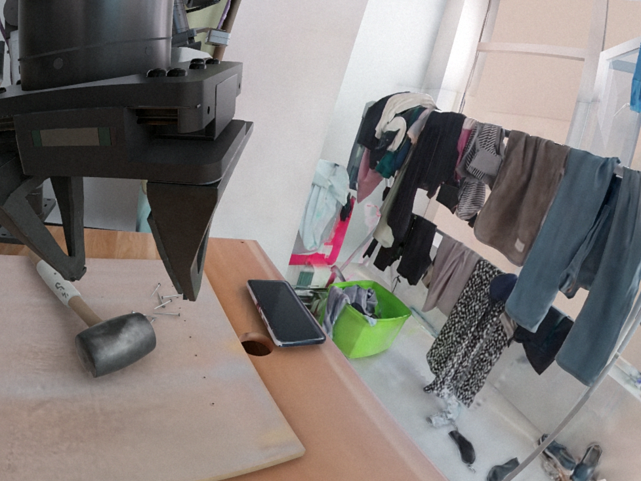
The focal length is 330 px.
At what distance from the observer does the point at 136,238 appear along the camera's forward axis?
1.905ft

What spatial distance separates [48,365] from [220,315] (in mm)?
244

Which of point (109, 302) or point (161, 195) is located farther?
point (109, 302)

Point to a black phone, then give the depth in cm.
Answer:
[281, 312], 48.8 cm

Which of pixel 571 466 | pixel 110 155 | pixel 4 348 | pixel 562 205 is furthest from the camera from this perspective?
pixel 571 466

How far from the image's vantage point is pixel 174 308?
41.5 cm

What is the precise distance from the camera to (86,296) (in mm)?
361

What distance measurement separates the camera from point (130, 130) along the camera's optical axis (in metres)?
0.07

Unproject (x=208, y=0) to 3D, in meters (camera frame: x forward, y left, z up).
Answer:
(0.462, 0.204, 0.439)

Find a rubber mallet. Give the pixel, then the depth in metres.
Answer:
(109, 335), 0.262 metres

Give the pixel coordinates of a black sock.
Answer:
[467,448]

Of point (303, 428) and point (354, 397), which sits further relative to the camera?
point (354, 397)

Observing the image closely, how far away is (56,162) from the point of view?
2.79 inches

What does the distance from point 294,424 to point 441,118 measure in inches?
52.93

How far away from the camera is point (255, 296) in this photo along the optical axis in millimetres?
507

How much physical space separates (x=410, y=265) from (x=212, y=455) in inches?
68.70

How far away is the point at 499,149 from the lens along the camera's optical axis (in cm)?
102.9

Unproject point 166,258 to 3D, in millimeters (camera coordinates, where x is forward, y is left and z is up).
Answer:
(106, 54, -6)

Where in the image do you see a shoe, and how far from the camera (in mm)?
(579,474), 888 mm

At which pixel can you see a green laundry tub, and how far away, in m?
(371, 306), 1.661 m

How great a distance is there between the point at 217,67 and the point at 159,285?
0.43m

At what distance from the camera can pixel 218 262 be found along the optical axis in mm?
602
